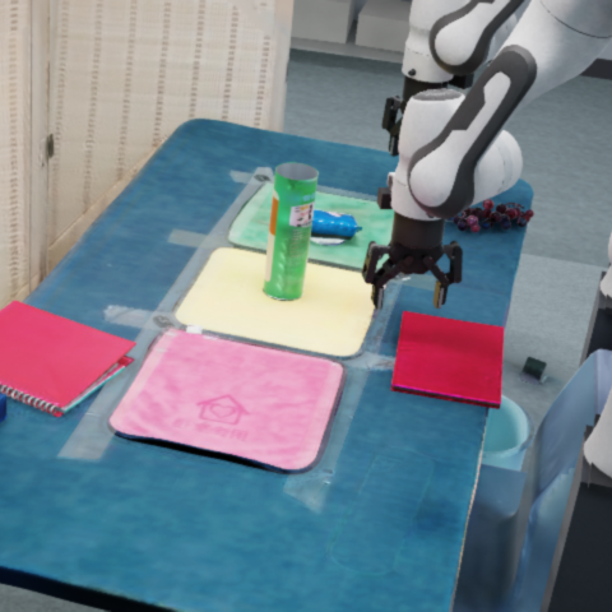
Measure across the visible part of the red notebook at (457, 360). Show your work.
Actual size ~ 15.6 cm
Edge pixels: (396, 351), (502, 368)
Size in pixels = sqrt((502 - 396)**2 + (368 - 351)**2) = 107 px
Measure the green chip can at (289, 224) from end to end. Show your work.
Actual size ~ 21.7 cm
Edge pixels: (281, 300), (297, 163)
Size in pixels = sqrt((297 - 281)**2 + (300 - 163)**2) = 138 px
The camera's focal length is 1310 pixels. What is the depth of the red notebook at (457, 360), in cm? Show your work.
Depth = focal length * actual size / size in pixels = 1310 * 15.6 / 107 = 191.0 cm
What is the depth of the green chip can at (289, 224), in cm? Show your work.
Depth = focal length * actual size / size in pixels = 1310 * 21.7 / 138 = 206.0 cm
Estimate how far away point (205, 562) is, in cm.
152.8
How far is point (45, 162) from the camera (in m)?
2.261
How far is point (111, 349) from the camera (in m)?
1.869
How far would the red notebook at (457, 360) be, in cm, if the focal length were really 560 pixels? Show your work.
Depth = focal length * actual size / size in pixels = 560 * 15.6 / 107 = 81.6 cm
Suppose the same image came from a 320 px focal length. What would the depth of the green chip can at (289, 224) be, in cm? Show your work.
Depth = focal length * actual size / size in pixels = 320 * 21.7 / 138 = 50.3 cm
